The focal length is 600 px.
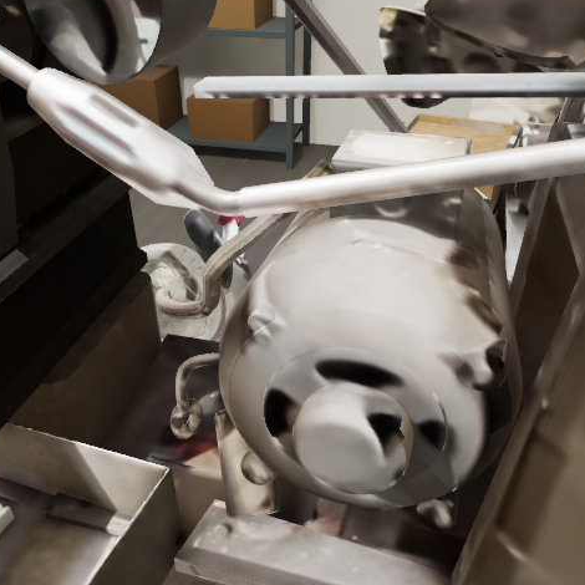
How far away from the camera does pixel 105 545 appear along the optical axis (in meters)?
0.44

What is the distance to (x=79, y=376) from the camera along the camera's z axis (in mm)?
475

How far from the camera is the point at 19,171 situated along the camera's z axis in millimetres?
416

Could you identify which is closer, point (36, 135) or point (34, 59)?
point (36, 135)

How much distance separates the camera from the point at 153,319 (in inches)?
23.61

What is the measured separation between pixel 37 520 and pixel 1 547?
0.03m

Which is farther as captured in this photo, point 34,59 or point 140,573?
point 34,59

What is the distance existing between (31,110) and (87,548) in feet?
1.09

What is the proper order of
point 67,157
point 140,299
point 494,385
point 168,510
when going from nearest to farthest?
point 494,385 < point 168,510 < point 67,157 < point 140,299

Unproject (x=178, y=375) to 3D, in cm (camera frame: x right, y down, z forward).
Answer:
(-7.3, 5.3, 38.3)

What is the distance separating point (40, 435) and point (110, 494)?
6.9cm

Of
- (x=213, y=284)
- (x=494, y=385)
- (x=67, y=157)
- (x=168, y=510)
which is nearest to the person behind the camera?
(x=494, y=385)

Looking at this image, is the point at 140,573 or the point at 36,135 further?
the point at 36,135

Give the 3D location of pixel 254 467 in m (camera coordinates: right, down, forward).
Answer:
(-0.023, 0.107, 0.361)

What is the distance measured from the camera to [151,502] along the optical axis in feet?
1.27

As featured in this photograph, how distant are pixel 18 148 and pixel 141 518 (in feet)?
0.86

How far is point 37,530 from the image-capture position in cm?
45.2

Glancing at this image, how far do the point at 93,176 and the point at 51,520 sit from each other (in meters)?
0.28

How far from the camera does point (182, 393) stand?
391 mm

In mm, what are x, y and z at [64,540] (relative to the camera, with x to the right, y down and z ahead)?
(-174, 189, 445)

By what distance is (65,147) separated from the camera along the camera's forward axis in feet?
1.52

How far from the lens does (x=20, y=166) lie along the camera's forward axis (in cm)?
41.7

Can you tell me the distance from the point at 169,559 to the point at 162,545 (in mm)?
24
